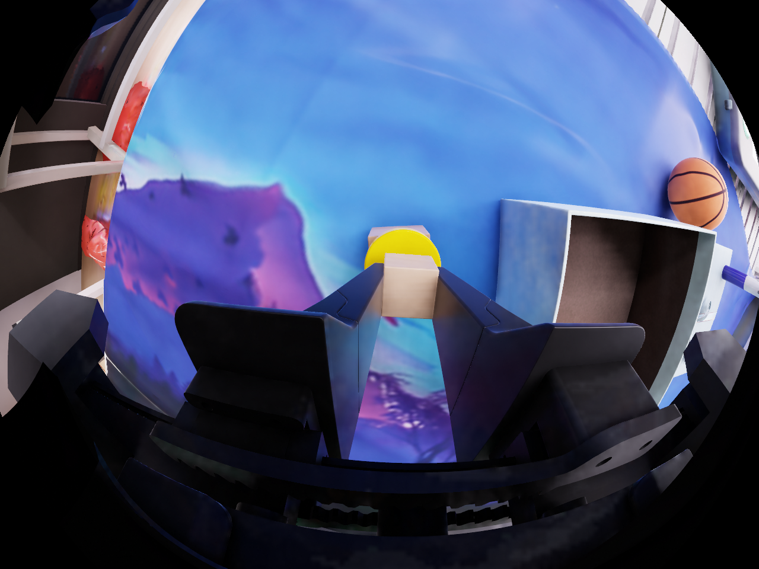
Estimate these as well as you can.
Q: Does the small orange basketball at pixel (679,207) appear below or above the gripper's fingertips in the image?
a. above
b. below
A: a
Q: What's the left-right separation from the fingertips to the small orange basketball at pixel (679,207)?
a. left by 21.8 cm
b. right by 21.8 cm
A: b
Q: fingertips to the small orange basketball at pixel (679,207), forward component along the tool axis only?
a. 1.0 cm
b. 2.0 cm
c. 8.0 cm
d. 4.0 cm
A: d
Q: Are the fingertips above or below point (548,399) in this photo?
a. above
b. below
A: a
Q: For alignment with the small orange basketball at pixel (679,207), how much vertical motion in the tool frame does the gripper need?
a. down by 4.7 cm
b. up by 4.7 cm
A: b
